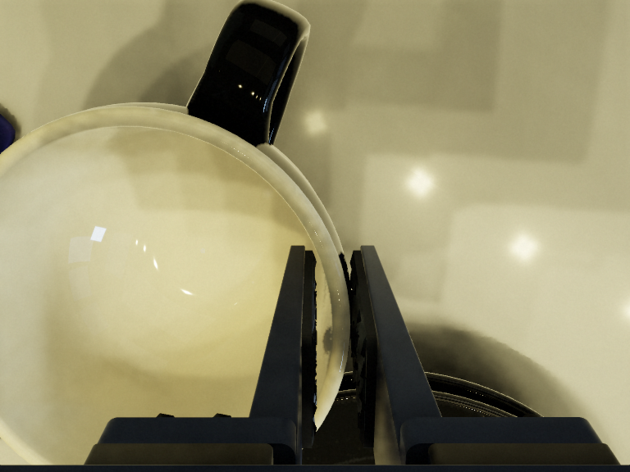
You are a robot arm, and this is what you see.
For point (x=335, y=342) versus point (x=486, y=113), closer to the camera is point (x=335, y=342).
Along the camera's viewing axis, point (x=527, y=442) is 0.089 metres out.
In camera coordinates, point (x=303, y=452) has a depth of 0.231 metres.
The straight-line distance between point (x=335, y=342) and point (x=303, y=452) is 0.086 metres.
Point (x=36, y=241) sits 0.196 metres from the camera.
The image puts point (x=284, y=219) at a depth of 0.208 metres.
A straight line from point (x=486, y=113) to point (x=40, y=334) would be 0.149 metres long.
